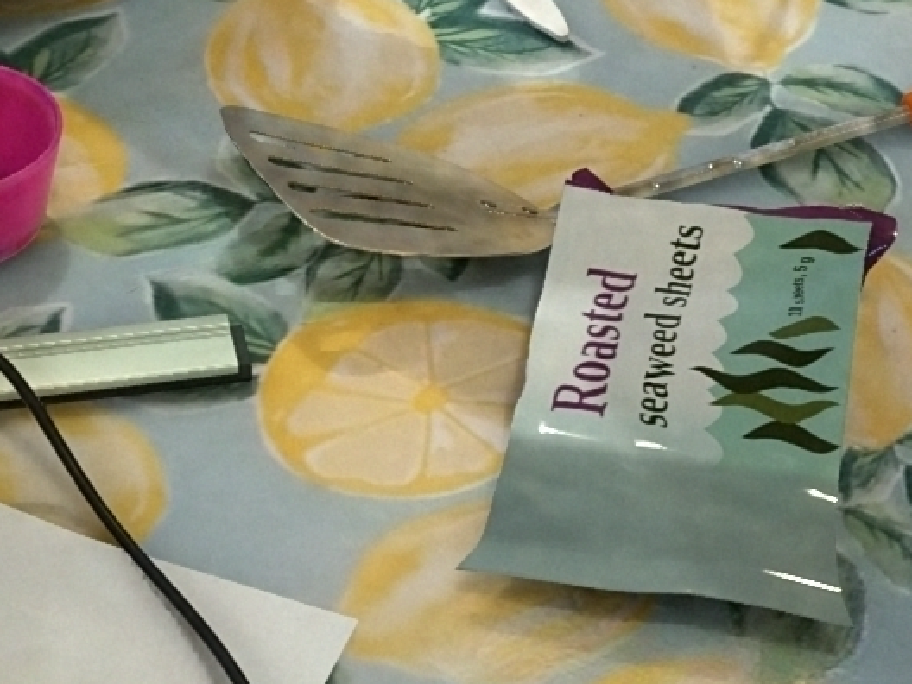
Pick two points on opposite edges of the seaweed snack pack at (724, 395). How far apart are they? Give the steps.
Real span ≈ 8.0 cm
Edges: (527, 366), (846, 414)
Span in the image = √((846 − 527)² + (414 − 366)²) = 323 px
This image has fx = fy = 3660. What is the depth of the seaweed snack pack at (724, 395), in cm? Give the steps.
Distance = focal length × real span ÷ span in the image = 3660 × 8.0 ÷ 323 = 90.7 cm
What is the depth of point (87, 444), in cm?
94.6
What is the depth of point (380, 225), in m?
0.979
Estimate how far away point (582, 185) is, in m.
0.973
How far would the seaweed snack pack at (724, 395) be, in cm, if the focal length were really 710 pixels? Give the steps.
Distance = focal length × real span ÷ span in the image = 710 × 8.0 ÷ 323 = 17.6 cm
